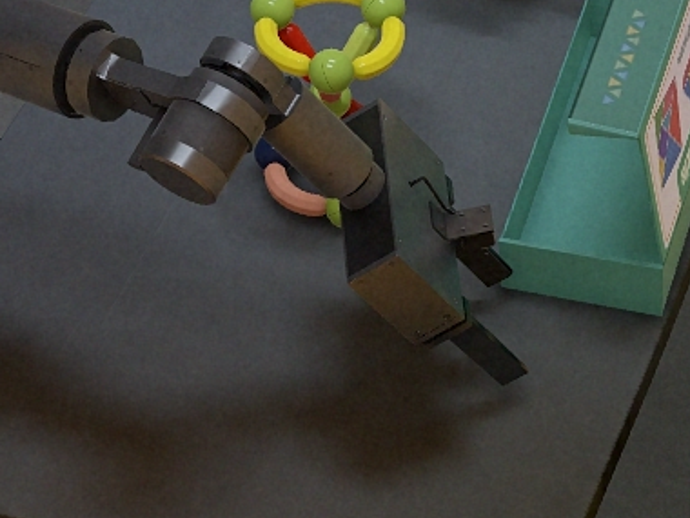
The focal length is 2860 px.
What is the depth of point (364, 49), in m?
2.208
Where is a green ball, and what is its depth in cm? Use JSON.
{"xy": [324, 75], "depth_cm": 213.4}
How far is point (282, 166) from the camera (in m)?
2.286
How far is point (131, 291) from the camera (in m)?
2.219
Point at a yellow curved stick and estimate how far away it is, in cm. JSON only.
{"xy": [385, 59], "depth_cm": 216.0}
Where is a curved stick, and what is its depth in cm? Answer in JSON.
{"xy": [309, 202], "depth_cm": 224.7}
